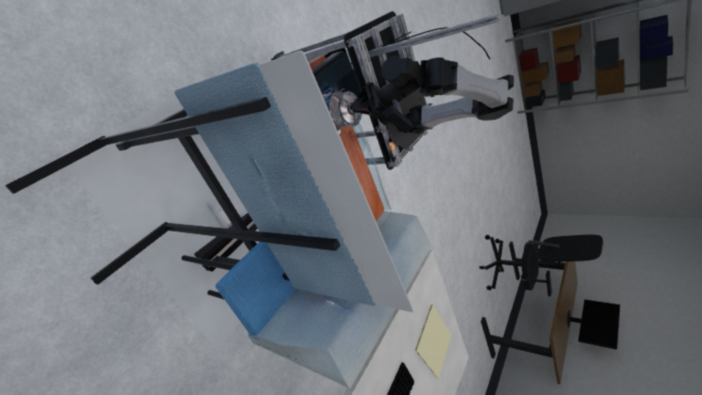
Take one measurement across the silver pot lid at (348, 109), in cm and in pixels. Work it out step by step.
True size ≈ 9.7 cm
Opposite edges: (344, 91), (353, 126)
Apparent size = √((353 - 344)² + (126 - 91)²) = 36 px
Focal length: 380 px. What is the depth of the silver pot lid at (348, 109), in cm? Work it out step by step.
Depth = focal length · true size / apparent size = 380 · 9.7 / 36 = 102.4 cm
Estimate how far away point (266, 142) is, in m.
0.83
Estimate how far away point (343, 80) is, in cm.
119.4
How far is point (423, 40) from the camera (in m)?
1.16
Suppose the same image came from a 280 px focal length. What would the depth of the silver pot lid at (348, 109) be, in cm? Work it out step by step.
Depth = focal length · true size / apparent size = 280 · 9.7 / 36 = 75.4 cm
